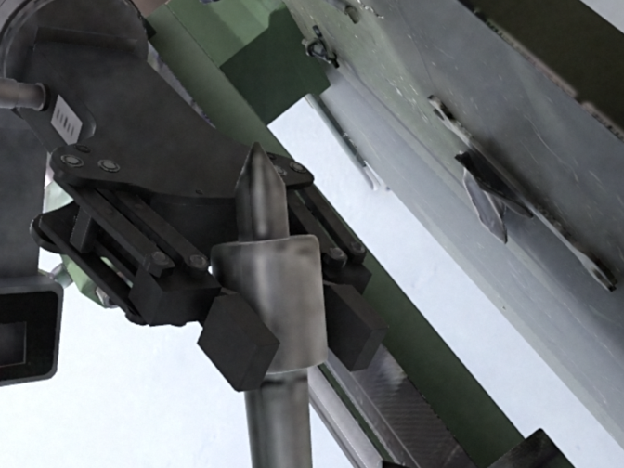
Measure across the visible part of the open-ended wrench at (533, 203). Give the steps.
Actual size ≈ 14.9 cm
Edge pixels: (429, 96), (616, 288)
Apparent size = √((616 − 429)² + (288 − 96)²) = 268 px
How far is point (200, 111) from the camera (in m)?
0.701
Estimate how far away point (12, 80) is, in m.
0.275
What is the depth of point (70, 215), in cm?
25.3
